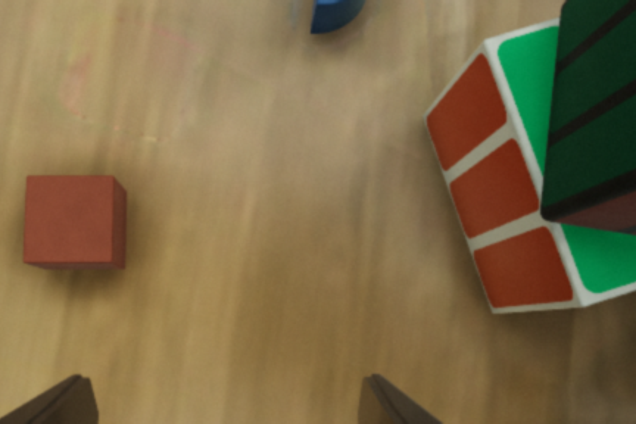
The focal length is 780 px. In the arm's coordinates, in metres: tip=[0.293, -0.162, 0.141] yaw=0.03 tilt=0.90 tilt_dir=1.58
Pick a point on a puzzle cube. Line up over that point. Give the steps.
Puzzle cube: pixel (489, 103)
Going straight down, the gripper lands at: (237, 363)
Error right in the image ~ 0.065 m
Error up in the image ~ 0.067 m
Image right, in the arm's axes = (cos(yaw), sin(yaw)) = (cos(0.03), sin(0.03)) = (1.000, 0.030)
Image up, in the arm's axes = (-sin(yaw), cos(yaw)) = (-0.030, 1.000)
Move = error right * image right + error up * image up = 0.065 * (1.000, 0.030) + 0.067 * (-0.030, 1.000) = (0.063, 0.069) m
New position = tip + move = (0.293, -0.162) + (0.063, 0.069) = (0.356, -0.093) m
Distance to move = sqrt(0.063**2 + 0.069**2) = 0.093 m
Already lined up (within 0.02 m)? 0.093 >= 0.02, so no
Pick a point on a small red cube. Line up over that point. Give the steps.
Small red cube: pixel (62, 224)
Going straight down, the gripper lands at: (237, 363)
Error right in the image ~ -0.050 m
Error up in the image ~ 0.041 m
Image right, in the arm's axes = (cos(yaw), sin(yaw)) = (cos(0.03), sin(0.03)) = (1.000, 0.030)
Image up, in the arm's axes = (-sin(yaw), cos(yaw)) = (-0.030, 1.000)
Move = error right * image right + error up * image up = -0.050 * (1.000, 0.030) + 0.041 * (-0.030, 1.000) = (-0.051, 0.040) m
New position = tip + move = (0.293, -0.162) + (-0.051, 0.040) = (0.242, -0.122) m
Distance to move = sqrt((-0.051)**2 + 0.040**2) = 0.065 m
Already lined up (within 0.02 m)? 0.065 >= 0.02, so no
